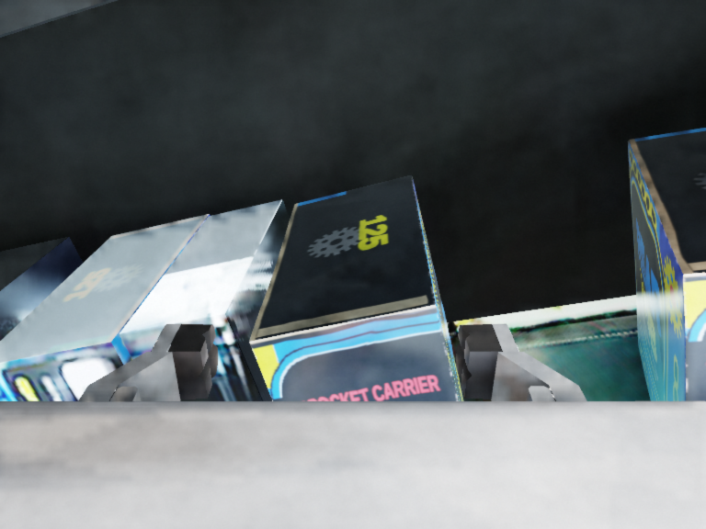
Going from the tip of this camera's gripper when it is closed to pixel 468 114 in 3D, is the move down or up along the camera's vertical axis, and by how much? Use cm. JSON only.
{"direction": "up", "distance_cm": 13.0}

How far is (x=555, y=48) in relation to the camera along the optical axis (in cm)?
37.7

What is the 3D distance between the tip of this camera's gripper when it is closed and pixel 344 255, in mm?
88

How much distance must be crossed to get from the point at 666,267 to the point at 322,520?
7.02 inches

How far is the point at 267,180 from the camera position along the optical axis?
44.5 centimetres

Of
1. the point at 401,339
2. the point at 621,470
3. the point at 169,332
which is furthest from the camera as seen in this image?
the point at 401,339

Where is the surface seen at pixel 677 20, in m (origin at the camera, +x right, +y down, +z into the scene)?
(0.205, -0.154, 0.361)

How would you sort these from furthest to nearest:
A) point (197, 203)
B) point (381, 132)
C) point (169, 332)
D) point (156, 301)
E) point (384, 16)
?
point (197, 203) → point (381, 132) → point (384, 16) → point (156, 301) → point (169, 332)

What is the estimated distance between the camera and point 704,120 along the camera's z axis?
388 millimetres

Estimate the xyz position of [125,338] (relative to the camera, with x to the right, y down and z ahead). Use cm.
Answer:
(-10.6, 3.4, 26.7)

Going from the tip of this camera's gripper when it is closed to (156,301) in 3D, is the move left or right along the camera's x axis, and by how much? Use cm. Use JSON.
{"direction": "left", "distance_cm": 9.3}

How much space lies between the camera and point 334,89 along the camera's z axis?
40.6 cm

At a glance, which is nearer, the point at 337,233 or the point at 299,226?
the point at 337,233

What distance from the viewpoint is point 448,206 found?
1.436 feet

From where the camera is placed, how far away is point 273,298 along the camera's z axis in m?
0.25

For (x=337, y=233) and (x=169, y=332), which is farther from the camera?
(x=337, y=233)

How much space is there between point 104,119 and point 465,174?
0.28 metres

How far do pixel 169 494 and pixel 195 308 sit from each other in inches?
6.51

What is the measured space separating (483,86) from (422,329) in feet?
0.78

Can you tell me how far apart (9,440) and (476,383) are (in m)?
0.12

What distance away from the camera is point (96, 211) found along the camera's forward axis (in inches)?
18.73

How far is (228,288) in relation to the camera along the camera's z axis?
27.8cm

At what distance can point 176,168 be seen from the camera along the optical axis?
0.45 metres

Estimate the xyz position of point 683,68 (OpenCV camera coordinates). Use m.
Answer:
(0.215, -0.128, 0.374)

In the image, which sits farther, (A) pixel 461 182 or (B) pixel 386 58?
(A) pixel 461 182

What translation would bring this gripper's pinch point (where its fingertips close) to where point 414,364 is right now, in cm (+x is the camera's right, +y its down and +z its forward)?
(2.9, 1.5, 3.9)

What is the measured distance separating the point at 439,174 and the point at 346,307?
22.8 cm
